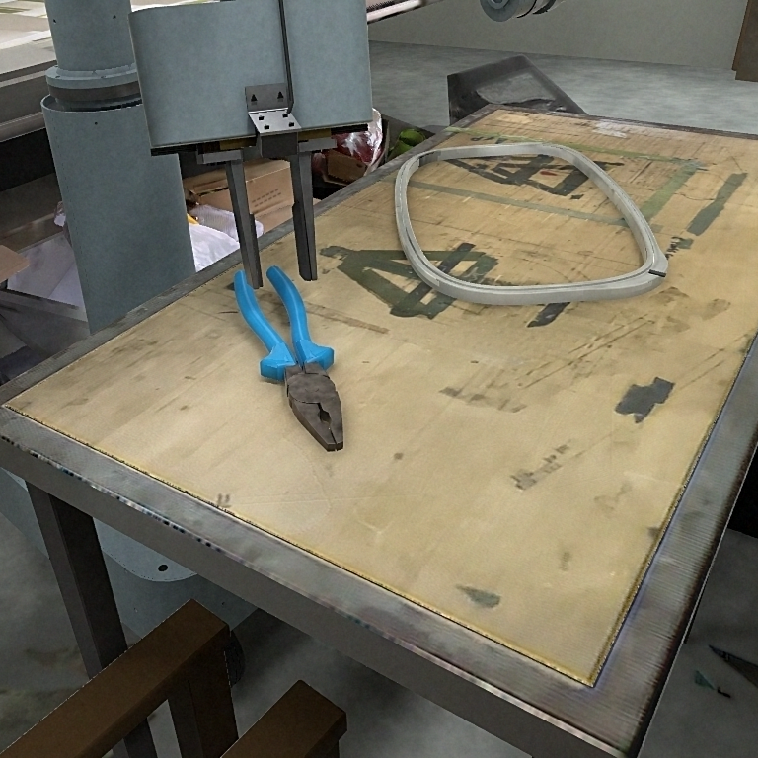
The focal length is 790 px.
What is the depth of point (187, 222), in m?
1.105
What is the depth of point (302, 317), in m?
0.575
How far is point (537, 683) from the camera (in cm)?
33.7
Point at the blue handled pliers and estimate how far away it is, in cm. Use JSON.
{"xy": [316, 386], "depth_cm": 51.0}
